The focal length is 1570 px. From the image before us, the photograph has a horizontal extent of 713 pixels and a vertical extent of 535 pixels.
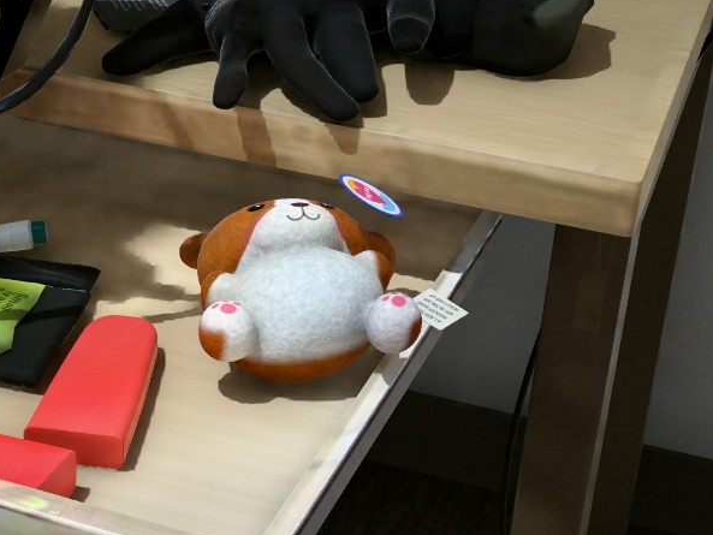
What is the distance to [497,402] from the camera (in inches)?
70.26

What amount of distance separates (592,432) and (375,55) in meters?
0.274

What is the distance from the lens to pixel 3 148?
94.1 cm

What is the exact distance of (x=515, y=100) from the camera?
0.839 m

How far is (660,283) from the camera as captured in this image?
159.0 centimetres

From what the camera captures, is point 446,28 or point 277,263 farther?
point 446,28

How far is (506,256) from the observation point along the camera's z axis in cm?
170.3

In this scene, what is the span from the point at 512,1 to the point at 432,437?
1030 mm

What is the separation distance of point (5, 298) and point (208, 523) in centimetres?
18.2

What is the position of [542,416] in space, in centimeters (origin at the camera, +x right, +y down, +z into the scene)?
(11.6, 9.3, 98.0)

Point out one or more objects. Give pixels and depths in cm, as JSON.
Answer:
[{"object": "plush toy", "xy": [309, 292], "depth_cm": 70.2}, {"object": "black pouch", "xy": [19, 368], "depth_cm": 70.6}]

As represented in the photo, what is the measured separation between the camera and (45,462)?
0.623 m

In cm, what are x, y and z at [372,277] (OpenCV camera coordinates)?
(0.7, 0.4, 72.7)

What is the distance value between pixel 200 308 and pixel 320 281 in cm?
10.4

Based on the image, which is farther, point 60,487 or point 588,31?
point 588,31

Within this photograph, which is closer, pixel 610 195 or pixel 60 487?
pixel 60 487

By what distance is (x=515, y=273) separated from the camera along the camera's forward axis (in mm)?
1709

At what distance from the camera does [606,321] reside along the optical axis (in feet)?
3.079
